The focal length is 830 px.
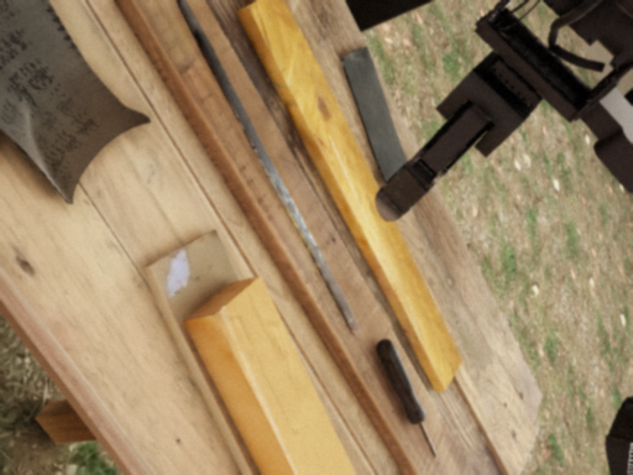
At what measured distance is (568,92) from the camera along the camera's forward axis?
0.63m

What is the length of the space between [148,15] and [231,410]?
307mm

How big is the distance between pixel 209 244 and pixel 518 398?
52.5 cm

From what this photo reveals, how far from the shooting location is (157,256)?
2.032 feet

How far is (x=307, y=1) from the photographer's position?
836 millimetres

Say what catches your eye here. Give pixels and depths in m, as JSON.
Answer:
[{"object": "light orange wooden plank", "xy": [287, 408], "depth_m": 0.631}, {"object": "dark grey sheet", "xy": [371, 120], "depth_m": 0.878}, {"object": "dark steel file", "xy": [184, 10], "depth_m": 0.669}, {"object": "cream wooden board", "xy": [191, 280], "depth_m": 0.625}, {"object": "yellow wooden plank", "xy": [286, 59], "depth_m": 0.772}, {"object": "black handled screwdriver", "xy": [390, 359], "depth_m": 0.775}]

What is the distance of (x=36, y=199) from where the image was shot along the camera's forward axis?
21.47 inches

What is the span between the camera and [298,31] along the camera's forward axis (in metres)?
0.80

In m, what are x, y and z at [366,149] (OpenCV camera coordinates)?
(0.052, -0.092, 0.868)

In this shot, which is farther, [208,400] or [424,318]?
[424,318]

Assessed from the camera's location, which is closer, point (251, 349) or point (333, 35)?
point (251, 349)

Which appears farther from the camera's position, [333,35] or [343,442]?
[333,35]

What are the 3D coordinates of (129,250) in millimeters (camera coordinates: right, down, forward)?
(-135, 9, 599)

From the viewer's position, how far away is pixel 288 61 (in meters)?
0.78

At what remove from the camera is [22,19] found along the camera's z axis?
56.4 centimetres

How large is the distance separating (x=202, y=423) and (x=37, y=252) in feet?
0.59

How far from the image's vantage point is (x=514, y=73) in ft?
2.00

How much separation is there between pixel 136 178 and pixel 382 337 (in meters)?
0.30
